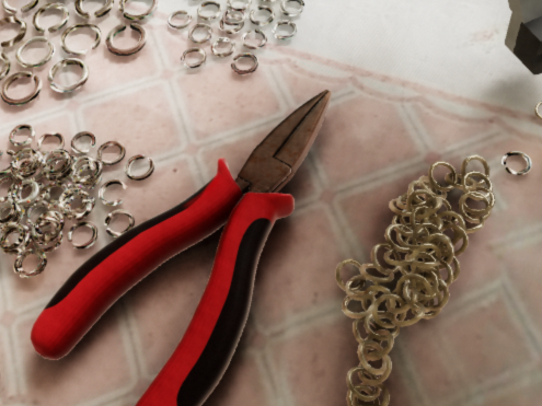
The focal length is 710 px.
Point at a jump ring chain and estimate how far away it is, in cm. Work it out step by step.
Location: (427, 212)
Endpoints: (348, 259), (443, 306)
Size in pixels = sqrt((443 - 348)^2 + (306 - 259)^2) = 106 px
Actual size ≈ 2.9 cm
Depth = focal length * actual size / size in pixels = 710 * 2.9 / 106 = 19.4 cm
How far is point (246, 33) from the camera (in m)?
0.27
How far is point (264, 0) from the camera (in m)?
0.27
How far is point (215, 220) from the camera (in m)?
0.22
